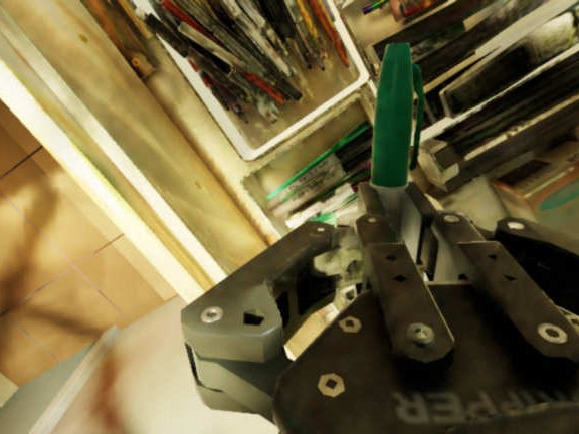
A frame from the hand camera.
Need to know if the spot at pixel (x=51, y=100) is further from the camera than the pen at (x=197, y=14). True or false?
False.
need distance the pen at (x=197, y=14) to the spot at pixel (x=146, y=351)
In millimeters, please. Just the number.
1022
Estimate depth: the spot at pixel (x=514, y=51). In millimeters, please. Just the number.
313
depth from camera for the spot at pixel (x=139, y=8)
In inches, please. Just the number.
12
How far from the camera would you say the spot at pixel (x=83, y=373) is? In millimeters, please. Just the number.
1188
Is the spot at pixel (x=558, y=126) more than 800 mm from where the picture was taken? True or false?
False.
